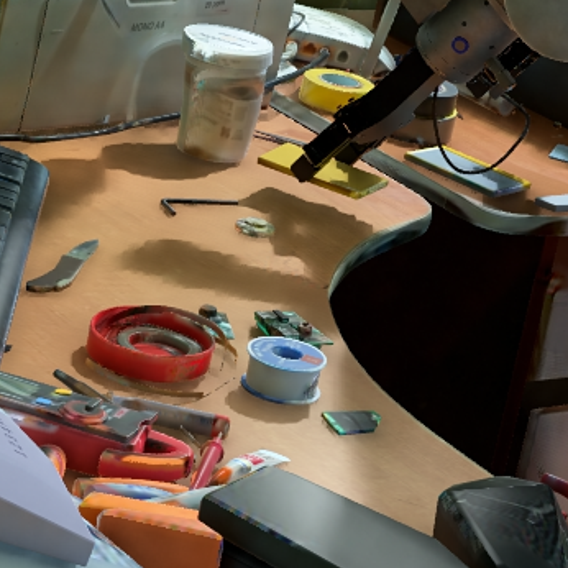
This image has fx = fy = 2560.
What's the camera's distance to the pale lavender box at pixel (27, 488)? Use meters. Answer: 1.34 meters, roughly.
More than 5.8 meters between the camera and the surface at (524, 97)? True or false? Answer: false
The surface at (135, 343) and the surface at (183, 115): which is further from the camera? Answer: The surface at (183, 115), it's more distant.
The surface at (363, 68) — depth? Use meters. Answer: 2.41 meters.
depth from camera for the surface at (540, 565)
Use meters. Answer: The camera is 1.43 meters from the surface at (540, 565).
Compute the depth of the surface at (107, 66) in camera coordinates. Use meters. Answer: It's about 2.16 meters away.
distance camera the surface at (138, 61)
Use meters. Answer: I'd estimate 2.18 meters.
How far is the pale lavender box at pixel (27, 488) located from the surface at (138, 61)? Use meters. Answer: roughly 0.89 meters
